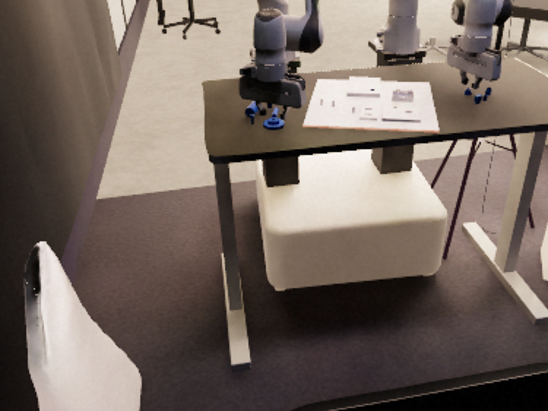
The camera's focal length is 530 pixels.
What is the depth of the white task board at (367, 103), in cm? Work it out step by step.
Physical span ≈ 38.3 cm
Edge pixels: (310, 101), (433, 106)
Span in the image = √((433 - 310)² + (106 - 101)²) = 123 px
Distance = focal length × physical span / span in the image = 530 × 38.3 / 123 = 165.0 cm
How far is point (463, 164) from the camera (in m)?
3.035
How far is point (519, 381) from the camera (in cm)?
175.7
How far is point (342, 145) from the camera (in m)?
1.440
